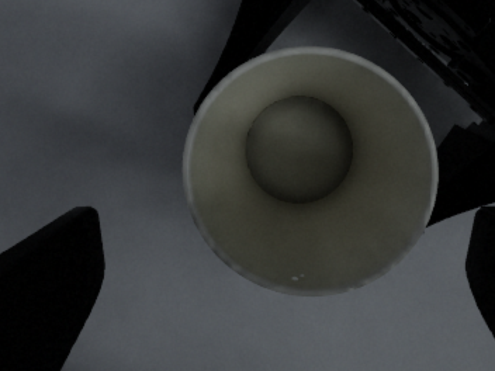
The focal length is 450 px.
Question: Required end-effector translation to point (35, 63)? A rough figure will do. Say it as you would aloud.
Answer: Twelve centimetres left, two centimetres up, twelve centimetres forward.

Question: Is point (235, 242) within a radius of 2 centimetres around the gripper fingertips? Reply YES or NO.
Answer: NO.

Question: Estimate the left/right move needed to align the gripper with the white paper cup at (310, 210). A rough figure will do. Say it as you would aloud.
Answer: One centimetre right.

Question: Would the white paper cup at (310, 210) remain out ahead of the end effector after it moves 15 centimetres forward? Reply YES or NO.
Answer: NO.

